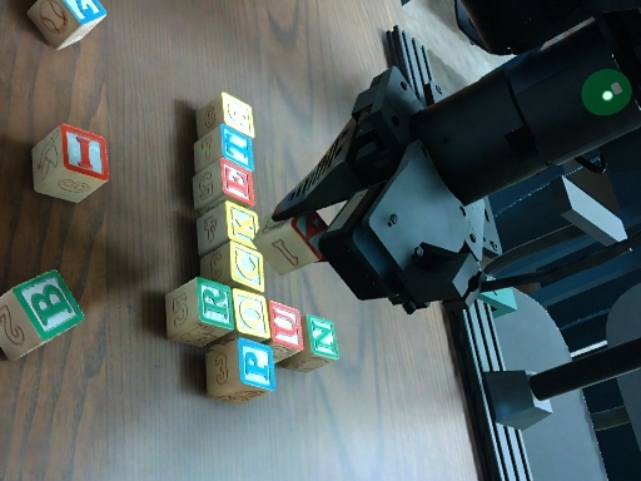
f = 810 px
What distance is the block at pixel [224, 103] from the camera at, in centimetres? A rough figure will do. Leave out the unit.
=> 59
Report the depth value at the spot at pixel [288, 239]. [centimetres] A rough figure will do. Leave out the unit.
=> 46
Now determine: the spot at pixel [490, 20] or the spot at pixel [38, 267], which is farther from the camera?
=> spot at pixel [38, 267]
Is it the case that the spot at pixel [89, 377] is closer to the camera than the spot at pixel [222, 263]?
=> Yep.
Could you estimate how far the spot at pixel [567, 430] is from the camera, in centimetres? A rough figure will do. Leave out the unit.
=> 152
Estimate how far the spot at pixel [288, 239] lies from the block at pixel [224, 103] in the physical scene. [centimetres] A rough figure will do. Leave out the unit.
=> 17
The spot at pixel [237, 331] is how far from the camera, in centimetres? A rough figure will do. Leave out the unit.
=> 50
